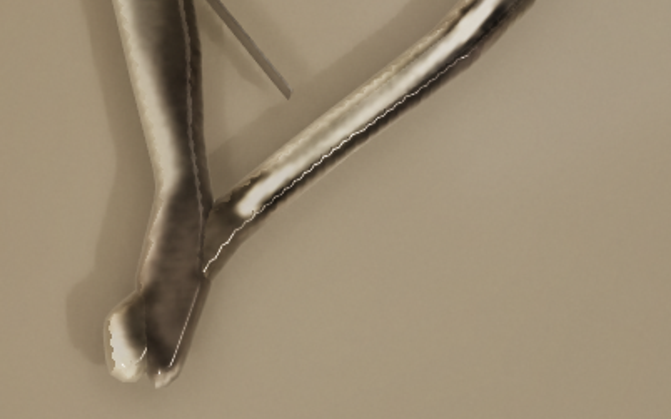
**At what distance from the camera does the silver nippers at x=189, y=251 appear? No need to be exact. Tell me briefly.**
It's about 0.11 metres away.

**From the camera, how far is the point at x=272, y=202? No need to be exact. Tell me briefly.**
0.11 metres or so.

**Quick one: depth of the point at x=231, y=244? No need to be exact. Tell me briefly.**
Close to 0.11 metres.

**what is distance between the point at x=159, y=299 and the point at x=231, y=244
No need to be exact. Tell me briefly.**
It comes to 0.01 metres.

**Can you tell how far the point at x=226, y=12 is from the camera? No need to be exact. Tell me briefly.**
It's 0.12 metres away.

